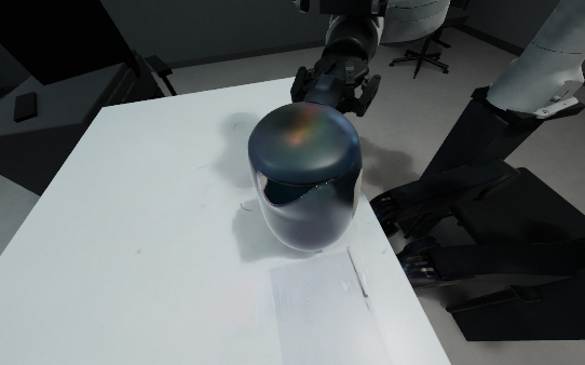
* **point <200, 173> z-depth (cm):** 53
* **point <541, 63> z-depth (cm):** 49
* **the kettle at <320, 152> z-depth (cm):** 19
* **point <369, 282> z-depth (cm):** 33
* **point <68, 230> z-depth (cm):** 45
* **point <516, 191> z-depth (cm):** 75
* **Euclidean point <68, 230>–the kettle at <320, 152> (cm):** 59
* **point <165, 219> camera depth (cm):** 45
